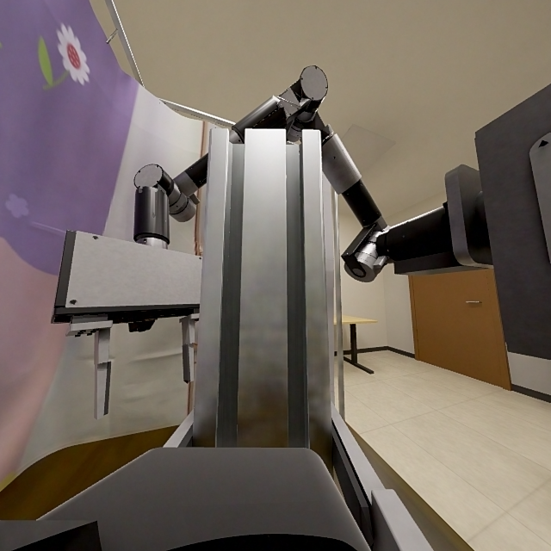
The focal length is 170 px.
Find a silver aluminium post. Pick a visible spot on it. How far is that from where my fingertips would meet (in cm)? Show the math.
Where the fingertips would meet: pixel (265, 413), depth ≈ 9.1 cm
Silver aluminium post: pixel (251, 340), depth ≈ 7.4 cm
Forward = object depth − fingertip depth = 7.4 − 9.1 = -1.7 cm
Right of the fingertips ≈ -0.5 cm
Down from the fingertips ≈ -4.8 cm
Straight-line distance = √(forward² + right² + down²) = √((-1.7)² + (-0.5)² + (-4.8)²) = 5.1 cm
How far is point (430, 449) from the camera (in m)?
1.166
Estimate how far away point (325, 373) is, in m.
0.072
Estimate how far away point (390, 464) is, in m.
1.059
